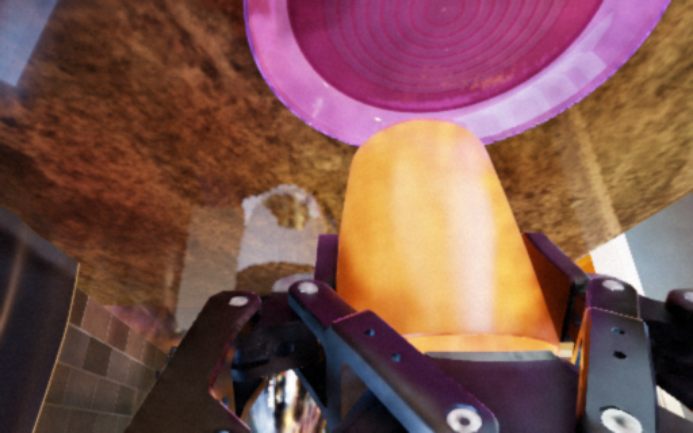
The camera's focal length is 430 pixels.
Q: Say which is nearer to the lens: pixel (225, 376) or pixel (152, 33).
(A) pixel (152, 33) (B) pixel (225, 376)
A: (B)
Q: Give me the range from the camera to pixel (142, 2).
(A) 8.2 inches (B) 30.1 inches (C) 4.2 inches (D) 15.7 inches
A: (A)
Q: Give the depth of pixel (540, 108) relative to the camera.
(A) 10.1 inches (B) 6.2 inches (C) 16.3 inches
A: (A)
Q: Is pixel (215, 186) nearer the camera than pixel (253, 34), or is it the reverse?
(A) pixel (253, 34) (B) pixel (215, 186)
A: (A)
